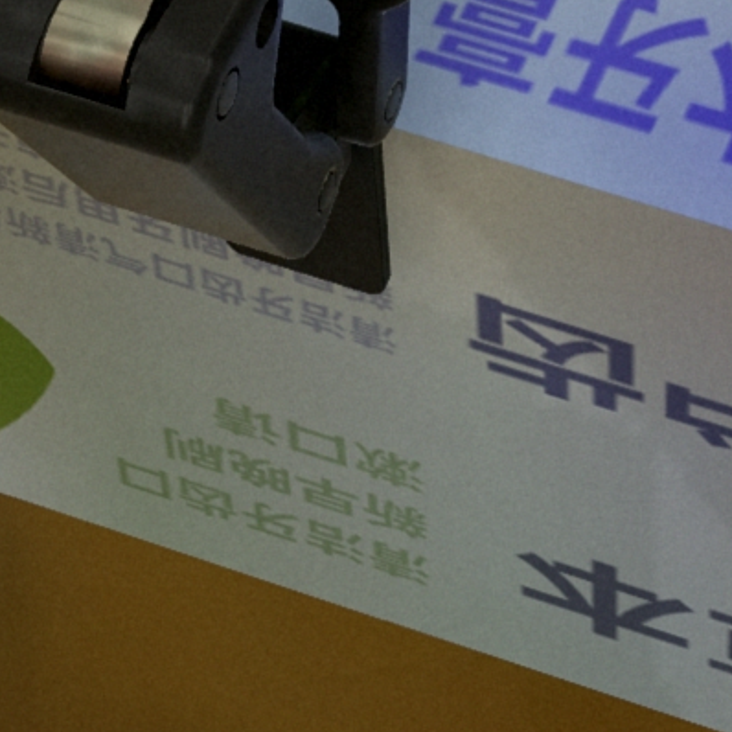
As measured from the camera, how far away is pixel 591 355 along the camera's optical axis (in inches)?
21.57

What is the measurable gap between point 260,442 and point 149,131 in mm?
153

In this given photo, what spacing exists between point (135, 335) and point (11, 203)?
0.090 feet

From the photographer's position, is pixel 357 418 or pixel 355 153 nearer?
pixel 355 153

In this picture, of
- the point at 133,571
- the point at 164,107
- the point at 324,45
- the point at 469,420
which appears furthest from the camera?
the point at 133,571

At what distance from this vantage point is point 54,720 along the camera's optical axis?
930mm

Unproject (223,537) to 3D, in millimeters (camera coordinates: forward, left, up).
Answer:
(625, 20, -24)

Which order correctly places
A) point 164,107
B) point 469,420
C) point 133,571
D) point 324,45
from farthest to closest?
1. point 133,571
2. point 469,420
3. point 324,45
4. point 164,107

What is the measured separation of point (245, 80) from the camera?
458 millimetres

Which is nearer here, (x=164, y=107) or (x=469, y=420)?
(x=164, y=107)

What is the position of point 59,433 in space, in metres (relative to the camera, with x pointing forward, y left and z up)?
(0.619, 0.043, -0.009)

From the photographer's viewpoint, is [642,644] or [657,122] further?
[642,644]

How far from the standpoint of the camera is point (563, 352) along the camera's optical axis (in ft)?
1.803

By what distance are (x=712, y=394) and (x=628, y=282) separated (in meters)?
0.022

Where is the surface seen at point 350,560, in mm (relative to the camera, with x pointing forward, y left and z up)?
(615, 2, -27)

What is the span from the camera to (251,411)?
0.592m

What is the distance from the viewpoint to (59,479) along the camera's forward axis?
630 millimetres

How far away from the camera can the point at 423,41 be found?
531mm

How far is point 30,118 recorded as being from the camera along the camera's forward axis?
1.498 ft

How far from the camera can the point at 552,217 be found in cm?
52.6

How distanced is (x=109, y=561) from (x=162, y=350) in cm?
30.4

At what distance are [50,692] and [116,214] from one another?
1.218 ft

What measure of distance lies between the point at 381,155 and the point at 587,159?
26mm
